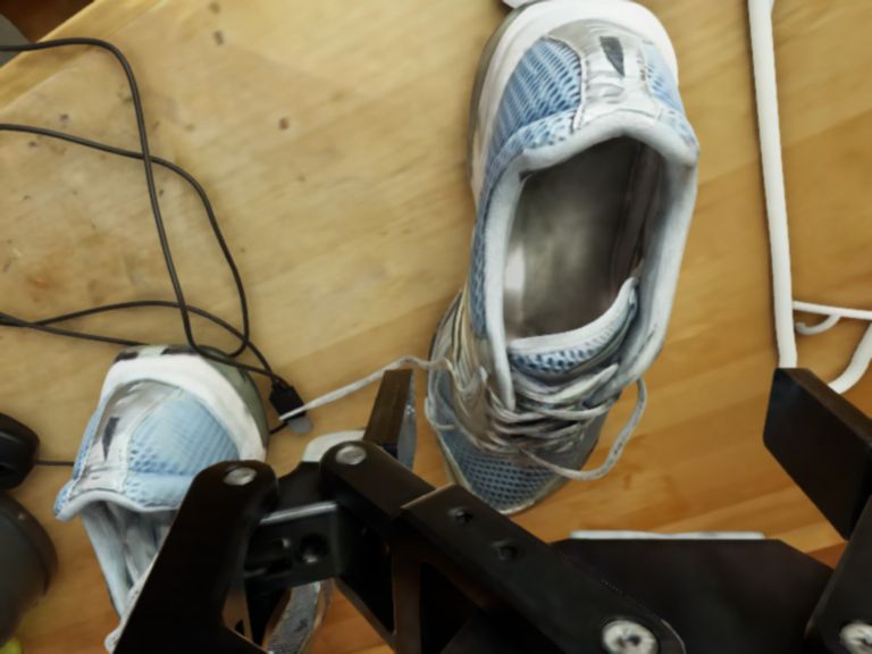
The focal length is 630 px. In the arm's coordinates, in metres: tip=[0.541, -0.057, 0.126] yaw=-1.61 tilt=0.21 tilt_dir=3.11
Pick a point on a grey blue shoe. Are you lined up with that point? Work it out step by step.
Grey blue shoe: pixel (593, 254)
Going straight down, the gripper lands at: (532, 199)
Error right in the picture ≈ 0.030 m
Error up in the picture ≈ -0.031 m
Picture right, in the arm's axes = (cos(yaw), sin(yaw)) = (cos(-1.61), sin(-1.61)) = (-0.039, -0.999)
Picture up, in the arm's axes = (-sin(yaw), cos(yaw)) = (0.999, -0.039)
Move = error right * picture right + error up * picture up = 0.030 * (-0.039, -0.999) + (-0.031) * (0.999, -0.039) = (-0.032, -0.029) m
Target = tip + move = (0.541, -0.057) + (-0.032, -0.029) = (0.509, -0.086) m
Length of the move = sqrt((-0.032)^2 + (-0.029)^2) = 0.043 m
Lined up (within 0.02 m)? 0.043 >= 0.02, so no
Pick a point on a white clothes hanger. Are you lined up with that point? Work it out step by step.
White clothes hanger: pixel (770, 130)
Going straight down, the gripper lands at: (532, 199)
Error right in the picture ≈ 0.105 m
Error up in the picture ≈ 0.022 m
Picture right, in the arm's axes = (cos(yaw), sin(yaw)) = (cos(-1.61), sin(-1.61)) = (-0.039, -0.999)
Picture up, in the arm's axes = (-sin(yaw), cos(yaw)) = (0.999, -0.039)
Move = error right * picture right + error up * picture up = 0.105 * (-0.039, -0.999) + 0.022 * (0.999, -0.039) = (0.018, -0.106) m
Target = tip + move = (0.541, -0.057) + (0.018, -0.106) = (0.559, -0.163) m
Length of the move = sqrt(0.018^2 + (-0.106)^2) = 0.108 m
Lined up (within 0.02 m)? 0.108 >= 0.02, so no
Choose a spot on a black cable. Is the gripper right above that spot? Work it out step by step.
Black cable: pixel (282, 403)
Going straight down, the gripper lands at: (532, 199)
Error right in the picture ≈ -0.137 m
Error up in the picture ≈ -0.130 m
Picture right, in the arm's axes = (cos(yaw), sin(yaw)) = (cos(-1.61), sin(-1.61)) = (-0.039, -0.999)
Picture up, in the arm's axes = (-sin(yaw), cos(yaw)) = (0.999, -0.039)
Move = error right * picture right + error up * picture up = -0.137 * (-0.039, -0.999) + (-0.130) * (0.999, -0.039) = (-0.125, 0.142) m
Target = tip + move = (0.541, -0.057) + (-0.125, 0.142) = (0.416, 0.085) m
Length of the move = sqrt((-0.125)^2 + 0.142^2) = 0.189 m
Lined up (within 0.02 m)? 0.189 >= 0.02, so no
